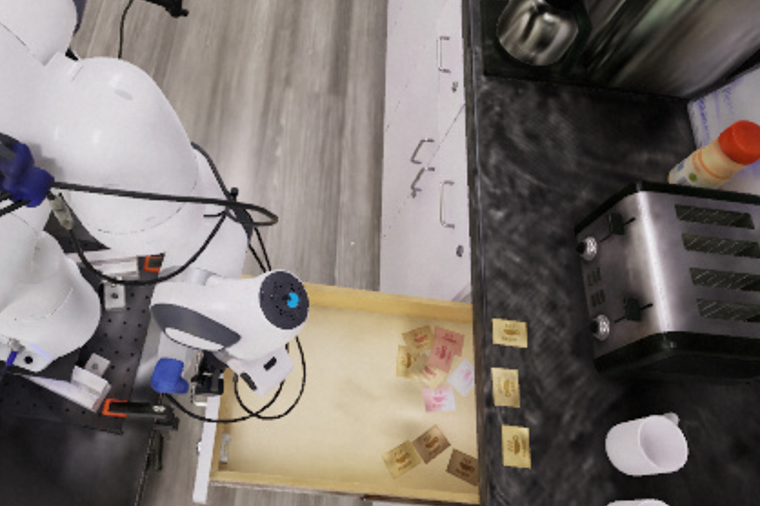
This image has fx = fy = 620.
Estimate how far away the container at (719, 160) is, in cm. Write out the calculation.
True size ≈ 7.1 cm
Edge pixels: (709, 144), (730, 176)
Apparent size = √((730 − 709)² + (176 − 144)²) = 38 px
Depth = focal length × true size ÷ apparent size = 620 × 7.1 ÷ 38 = 115.8 cm
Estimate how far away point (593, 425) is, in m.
0.991
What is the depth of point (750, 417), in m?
1.040
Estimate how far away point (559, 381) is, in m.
1.013
